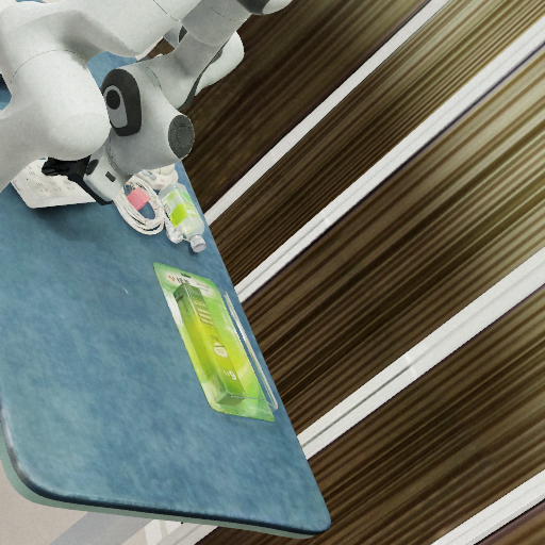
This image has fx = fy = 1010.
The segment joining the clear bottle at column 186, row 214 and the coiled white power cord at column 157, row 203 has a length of 7 cm.
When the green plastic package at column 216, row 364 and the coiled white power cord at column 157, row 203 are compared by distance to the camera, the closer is the green plastic package.
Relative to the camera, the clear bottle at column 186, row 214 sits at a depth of 218 cm.
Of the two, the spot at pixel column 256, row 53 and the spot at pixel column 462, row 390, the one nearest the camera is the spot at pixel column 462, row 390.
